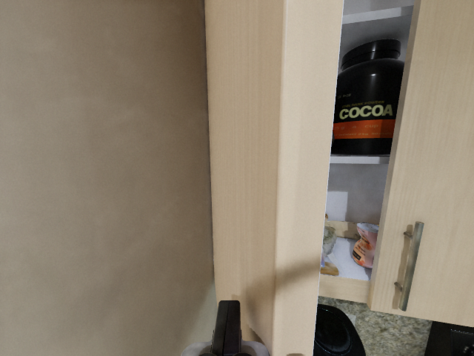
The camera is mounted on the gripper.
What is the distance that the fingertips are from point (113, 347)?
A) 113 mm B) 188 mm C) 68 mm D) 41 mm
B)

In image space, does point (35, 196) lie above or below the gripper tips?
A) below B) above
B)

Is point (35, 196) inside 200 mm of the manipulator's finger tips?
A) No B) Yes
B)

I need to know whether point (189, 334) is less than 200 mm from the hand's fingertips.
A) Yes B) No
B)

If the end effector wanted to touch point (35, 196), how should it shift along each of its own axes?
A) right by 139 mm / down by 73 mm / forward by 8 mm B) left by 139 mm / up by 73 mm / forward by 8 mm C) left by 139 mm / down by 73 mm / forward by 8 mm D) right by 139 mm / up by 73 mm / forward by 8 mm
B)

